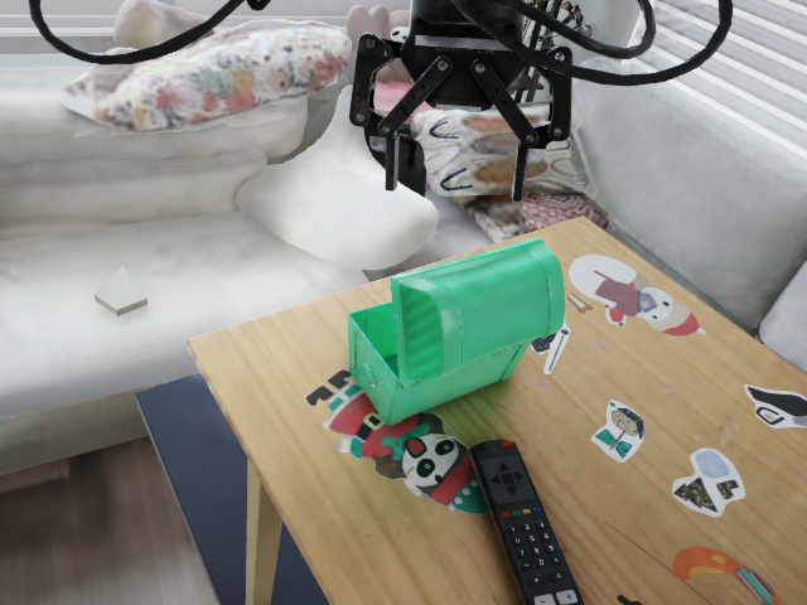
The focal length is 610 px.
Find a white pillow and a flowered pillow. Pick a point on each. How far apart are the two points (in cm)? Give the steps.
White pillow: at (314, 218), depth ≈ 143.1 cm
Flowered pillow: at (238, 76), depth ≈ 139.8 cm
Offset in the image plane ≈ 36.4 cm
Depth offset = 143.1 − 139.8 = 3.3 cm
Distance = √(offset in the image plane² + depth offset²) = √(36.4² + 3.3²) = 36.5 cm
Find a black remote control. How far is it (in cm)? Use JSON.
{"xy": [539, 575], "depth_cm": 38.3}
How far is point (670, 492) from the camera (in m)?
0.466
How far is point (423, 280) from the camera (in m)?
0.401
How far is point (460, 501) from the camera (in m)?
0.432
